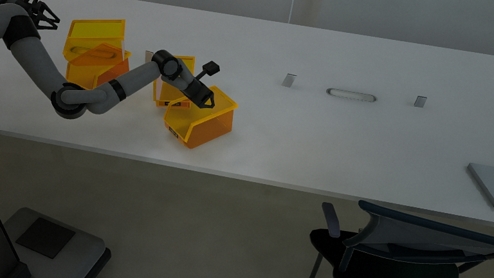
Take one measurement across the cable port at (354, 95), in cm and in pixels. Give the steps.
Actual size ≈ 22.6 cm
Opposite edges: (326, 91), (377, 99)
Apparent size = √((377 - 326)² + (99 - 91)²) = 52 px
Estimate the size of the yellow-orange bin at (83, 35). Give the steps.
Actual size ≈ 21.4 cm
Opposite edges: (65, 42), (124, 42)
Apparent size = 124 - 65 = 59 px
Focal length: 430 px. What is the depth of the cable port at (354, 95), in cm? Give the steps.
Depth = focal length · actual size / apparent size = 430 · 22.6 / 52 = 186.9 cm
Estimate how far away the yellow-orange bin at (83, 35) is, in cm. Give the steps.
Depth = focal length · actual size / apparent size = 430 · 21.4 / 59 = 156.0 cm
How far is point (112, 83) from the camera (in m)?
1.175
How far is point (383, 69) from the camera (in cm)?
208.0
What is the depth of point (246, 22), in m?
2.334
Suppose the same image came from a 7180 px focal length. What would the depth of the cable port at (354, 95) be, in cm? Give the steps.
Depth = focal length · actual size / apparent size = 7180 · 22.6 / 52 = 3120.5 cm
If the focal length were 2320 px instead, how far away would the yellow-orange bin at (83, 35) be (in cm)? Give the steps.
Depth = focal length · actual size / apparent size = 2320 · 21.4 / 59 = 841.5 cm
